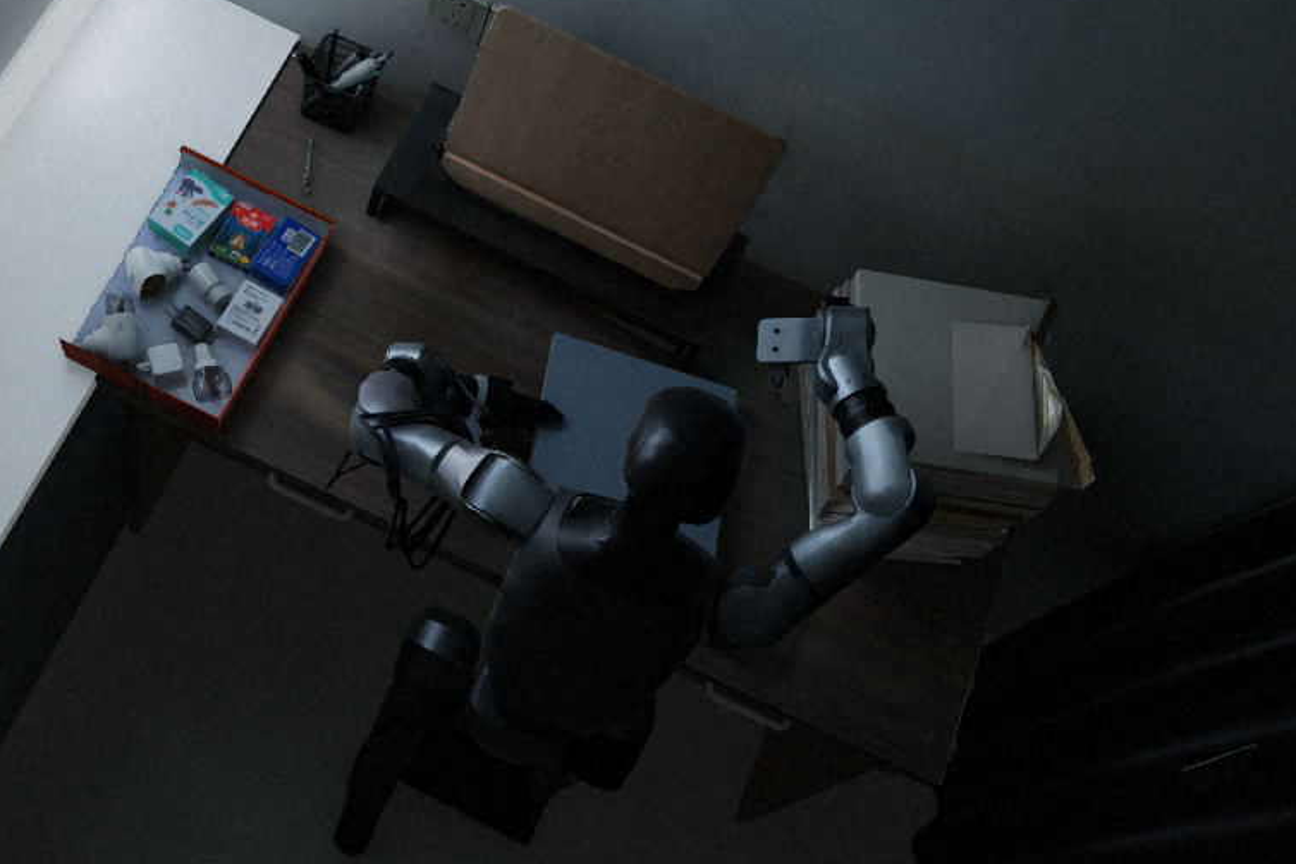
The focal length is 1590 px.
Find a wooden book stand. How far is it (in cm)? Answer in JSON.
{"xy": [519, 129], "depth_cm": 196.4}
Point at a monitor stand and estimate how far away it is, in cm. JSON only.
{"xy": [621, 296], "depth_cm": 203.8}
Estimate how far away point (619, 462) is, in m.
1.98
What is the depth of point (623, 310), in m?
2.03
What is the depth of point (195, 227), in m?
2.01
